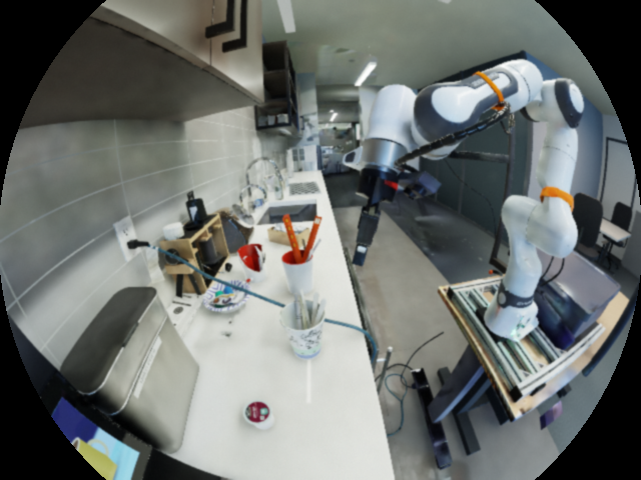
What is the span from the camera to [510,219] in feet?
1.431

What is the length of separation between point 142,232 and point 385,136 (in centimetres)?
68.3

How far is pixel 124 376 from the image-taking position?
171 mm

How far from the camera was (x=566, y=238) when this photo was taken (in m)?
0.264

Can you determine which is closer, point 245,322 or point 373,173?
point 373,173

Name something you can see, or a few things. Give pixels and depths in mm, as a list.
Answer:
- white coffee pod [255,417]: 265 mm
- patterned paper coffee cup [310,340]: 391 mm

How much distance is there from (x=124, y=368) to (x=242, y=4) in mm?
671

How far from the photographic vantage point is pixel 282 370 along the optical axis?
402 millimetres

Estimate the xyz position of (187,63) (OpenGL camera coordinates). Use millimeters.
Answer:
(-223, 297, -241)

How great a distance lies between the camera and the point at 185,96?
1.339 ft

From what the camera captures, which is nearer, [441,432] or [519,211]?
[519,211]

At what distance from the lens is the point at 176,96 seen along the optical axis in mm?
385

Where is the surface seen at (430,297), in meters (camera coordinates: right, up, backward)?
(0.998, -0.524, -1.805)

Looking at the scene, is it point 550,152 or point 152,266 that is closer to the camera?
point 550,152

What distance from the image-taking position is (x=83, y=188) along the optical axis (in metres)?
0.285

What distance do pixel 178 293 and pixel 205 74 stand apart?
0.634 m

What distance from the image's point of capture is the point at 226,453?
0.223 meters

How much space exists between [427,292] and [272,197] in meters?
1.655
